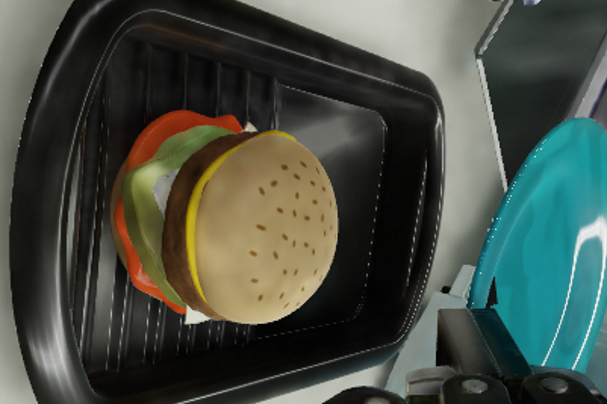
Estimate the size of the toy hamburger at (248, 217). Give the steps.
Actual span ≈ 7.7 cm
Endpoints: (109, 217), (337, 217)
Span in the image = 337 - 109 = 228 px
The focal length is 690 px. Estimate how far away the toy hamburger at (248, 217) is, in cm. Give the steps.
Depth = focal length × actual span / span in the image = 690 × 7.7 / 228 = 23.3 cm
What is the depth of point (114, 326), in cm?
25.6
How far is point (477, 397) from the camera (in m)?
0.120
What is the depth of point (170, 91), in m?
0.255
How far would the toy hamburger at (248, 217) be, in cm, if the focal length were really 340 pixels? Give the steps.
Depth = focal length × actual span / span in the image = 340 × 7.7 / 228 = 11.5 cm
